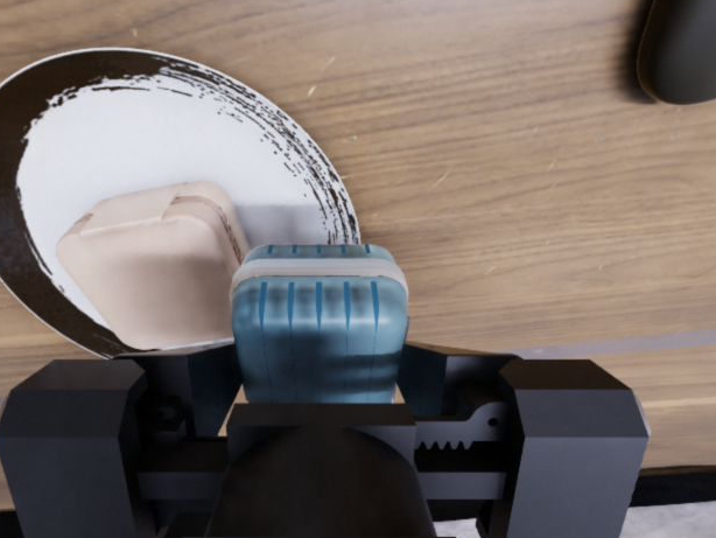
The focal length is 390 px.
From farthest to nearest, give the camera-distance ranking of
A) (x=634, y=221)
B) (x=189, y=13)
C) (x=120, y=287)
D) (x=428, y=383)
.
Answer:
1. (x=634, y=221)
2. (x=120, y=287)
3. (x=189, y=13)
4. (x=428, y=383)

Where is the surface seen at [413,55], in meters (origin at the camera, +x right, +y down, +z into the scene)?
(0.028, -0.112, 0.217)

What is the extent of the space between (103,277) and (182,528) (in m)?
0.48

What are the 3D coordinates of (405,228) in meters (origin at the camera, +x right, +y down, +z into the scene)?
(0.032, -0.028, 0.279)

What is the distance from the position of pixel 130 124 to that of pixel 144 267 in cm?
8.3

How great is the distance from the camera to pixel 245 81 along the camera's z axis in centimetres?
21.6

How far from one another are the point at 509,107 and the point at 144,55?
7.79 inches

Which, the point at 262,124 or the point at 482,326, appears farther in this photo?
the point at 482,326

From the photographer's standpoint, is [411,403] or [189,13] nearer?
[411,403]

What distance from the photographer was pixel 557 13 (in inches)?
8.38

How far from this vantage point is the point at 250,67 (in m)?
0.21

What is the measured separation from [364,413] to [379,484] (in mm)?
21

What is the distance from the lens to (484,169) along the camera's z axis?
0.26 metres

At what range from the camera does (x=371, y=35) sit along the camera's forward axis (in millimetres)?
210

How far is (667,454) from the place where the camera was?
49.7cm

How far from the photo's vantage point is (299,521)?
0.07m

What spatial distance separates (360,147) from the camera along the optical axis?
0.24m
